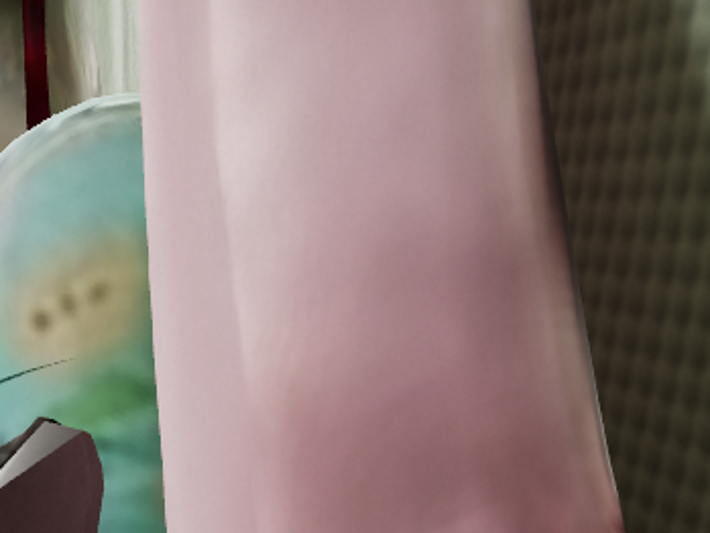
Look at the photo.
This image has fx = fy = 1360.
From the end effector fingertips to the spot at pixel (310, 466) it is 28 mm.
